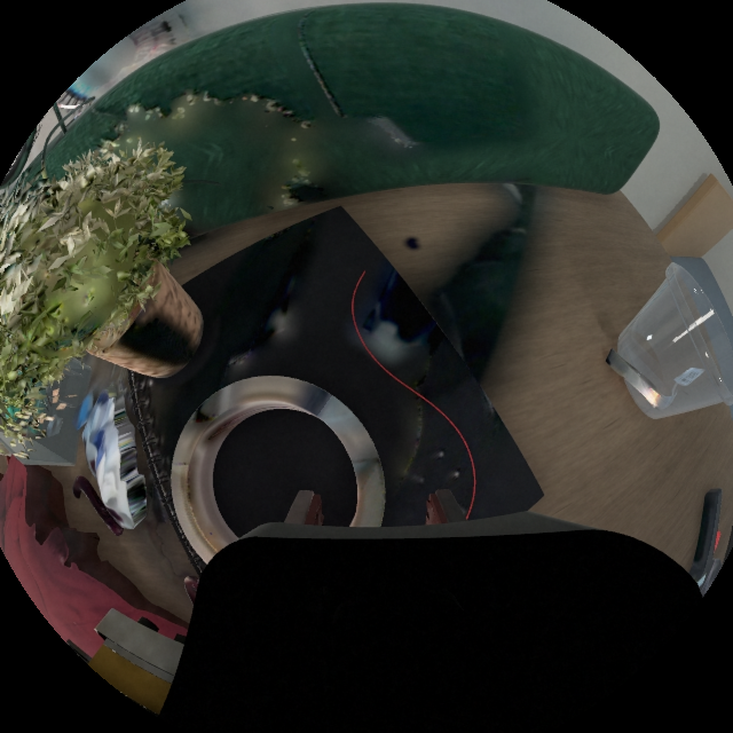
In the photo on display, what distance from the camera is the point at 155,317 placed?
103 millimetres

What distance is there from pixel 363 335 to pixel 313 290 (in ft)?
0.139

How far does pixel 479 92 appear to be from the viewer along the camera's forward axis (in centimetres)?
11.3

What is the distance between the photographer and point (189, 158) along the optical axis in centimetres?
11.8

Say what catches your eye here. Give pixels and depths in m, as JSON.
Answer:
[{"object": "clear plastic tub", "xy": [678, 333], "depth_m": 0.093}, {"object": "small potted plant", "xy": [68, 283], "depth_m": 0.047}, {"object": "tape roll", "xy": [219, 408], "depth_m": 0.114}]

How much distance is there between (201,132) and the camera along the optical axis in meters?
0.105

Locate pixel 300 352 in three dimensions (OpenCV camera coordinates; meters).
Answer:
(-0.035, -0.008, 0.149)

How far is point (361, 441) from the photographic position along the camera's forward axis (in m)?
0.111

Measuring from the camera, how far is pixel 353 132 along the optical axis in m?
0.137

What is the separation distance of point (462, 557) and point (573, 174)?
0.345m

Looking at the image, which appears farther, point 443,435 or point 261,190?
point 261,190

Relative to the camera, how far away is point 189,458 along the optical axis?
0.106 meters

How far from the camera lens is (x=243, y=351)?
0.488ft

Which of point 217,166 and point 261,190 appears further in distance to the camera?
point 261,190

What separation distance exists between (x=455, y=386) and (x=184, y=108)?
223 millimetres

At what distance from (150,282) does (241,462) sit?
10.2cm

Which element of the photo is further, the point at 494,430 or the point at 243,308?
the point at 243,308

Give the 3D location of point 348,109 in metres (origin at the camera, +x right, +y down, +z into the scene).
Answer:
(-0.011, -0.156, 0.120)
